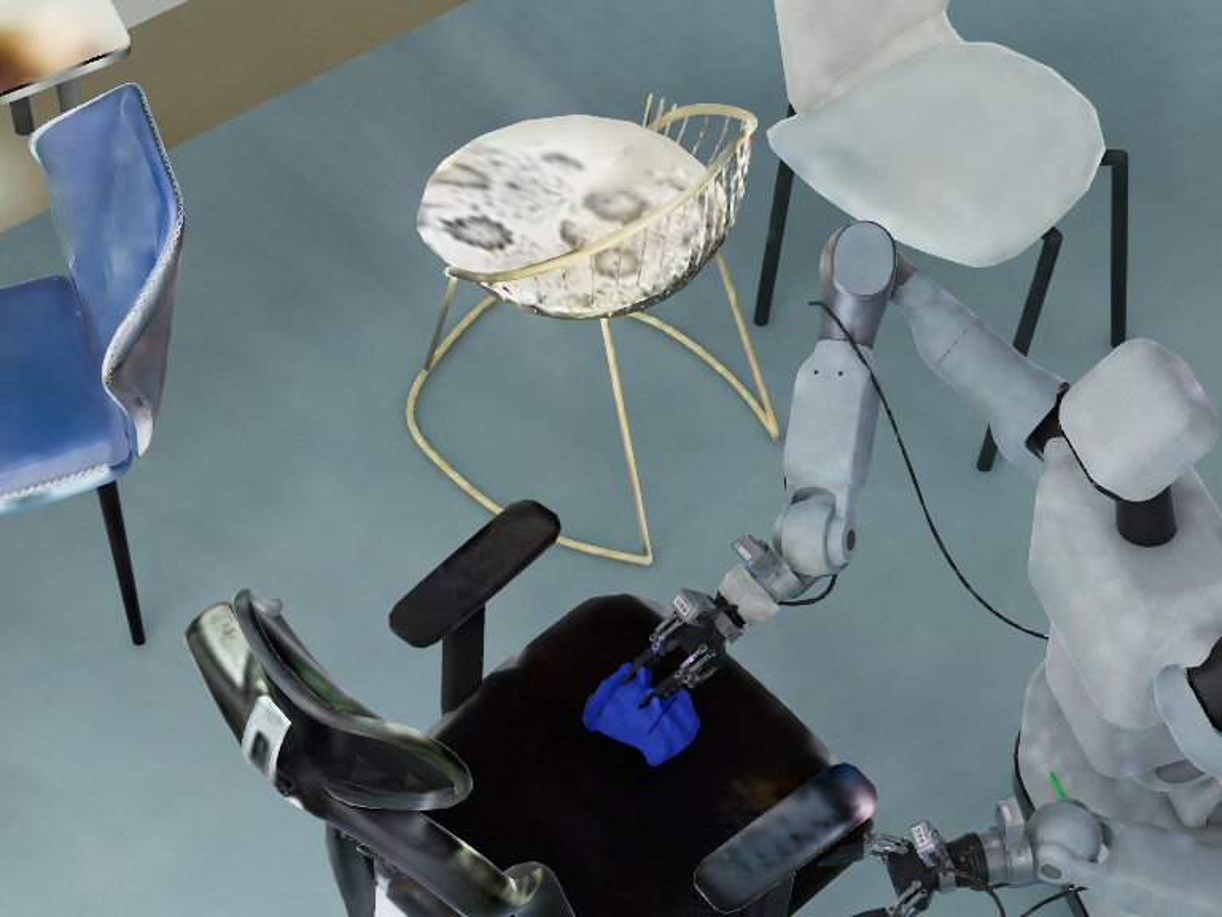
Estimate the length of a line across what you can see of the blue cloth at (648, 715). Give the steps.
Physical span ≈ 13.6 cm
Edges: (598, 687), (692, 741)
Span in the image = √((692 − 598)² + (741 − 687)²) = 108 px
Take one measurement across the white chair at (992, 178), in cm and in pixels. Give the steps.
Physical span ≈ 52.9 cm
Edges: (778, 164), (1127, 187)
Span in the image = √((1127 − 778)² + (187 − 164)²) = 350 px
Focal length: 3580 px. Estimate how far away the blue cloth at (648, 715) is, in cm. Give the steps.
Distance from the camera = focal length × physical span ÷ span in the image = 3580 × 13.6 ÷ 108 = 450.8 cm
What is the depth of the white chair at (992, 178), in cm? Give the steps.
Distance from the camera = focal length × physical span ÷ span in the image = 3580 × 52.9 ÷ 350 = 541.1 cm
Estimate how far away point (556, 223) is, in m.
5.144
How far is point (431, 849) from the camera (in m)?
3.816
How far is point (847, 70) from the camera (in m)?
5.377
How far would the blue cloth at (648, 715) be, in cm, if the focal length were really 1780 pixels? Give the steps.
Distance from the camera = focal length × physical span ÷ span in the image = 1780 × 13.6 ÷ 108 = 224.1 cm
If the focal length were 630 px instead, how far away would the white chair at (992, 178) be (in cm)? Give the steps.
Distance from the camera = focal length × physical span ÷ span in the image = 630 × 52.9 ÷ 350 = 95.2 cm
